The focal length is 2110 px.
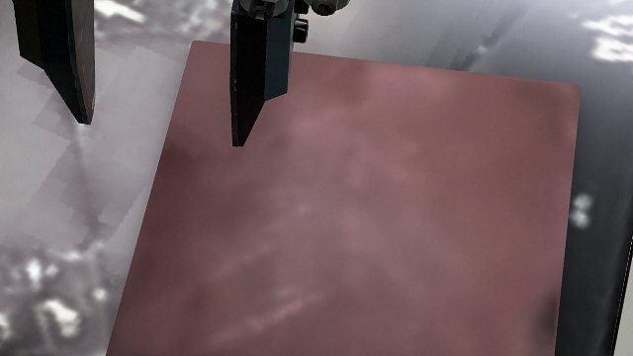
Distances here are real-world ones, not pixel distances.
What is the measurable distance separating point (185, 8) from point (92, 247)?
0.075 m

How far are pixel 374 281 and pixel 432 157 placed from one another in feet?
0.126

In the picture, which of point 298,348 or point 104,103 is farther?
point 104,103

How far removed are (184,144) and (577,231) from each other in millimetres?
98

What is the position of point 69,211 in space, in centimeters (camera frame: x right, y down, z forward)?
(-5.9, 0.8, 50.9)

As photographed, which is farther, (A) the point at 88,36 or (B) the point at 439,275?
(B) the point at 439,275

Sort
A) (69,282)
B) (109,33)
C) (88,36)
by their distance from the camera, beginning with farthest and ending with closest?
(109,33) → (69,282) → (88,36)

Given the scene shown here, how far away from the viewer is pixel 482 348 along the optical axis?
0.490m

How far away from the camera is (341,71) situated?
53.2 cm

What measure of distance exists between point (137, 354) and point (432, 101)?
10.1cm

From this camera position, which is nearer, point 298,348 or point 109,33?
point 298,348

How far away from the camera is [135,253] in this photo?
500mm

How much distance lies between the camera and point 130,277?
496mm

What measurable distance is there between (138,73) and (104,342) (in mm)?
77

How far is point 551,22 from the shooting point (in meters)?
0.547

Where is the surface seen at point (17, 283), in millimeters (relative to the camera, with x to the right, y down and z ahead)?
(-70, 25, 497)

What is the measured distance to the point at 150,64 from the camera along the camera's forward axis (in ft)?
1.751

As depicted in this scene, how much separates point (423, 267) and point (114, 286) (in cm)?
7.3

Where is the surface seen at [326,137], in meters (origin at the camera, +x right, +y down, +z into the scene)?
(0.003, -0.010, 0.521)

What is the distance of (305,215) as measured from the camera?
508mm

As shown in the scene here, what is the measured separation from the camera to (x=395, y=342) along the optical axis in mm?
490

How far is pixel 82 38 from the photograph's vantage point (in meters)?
0.458

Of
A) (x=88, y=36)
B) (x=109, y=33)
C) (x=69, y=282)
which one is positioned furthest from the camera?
(x=109, y=33)
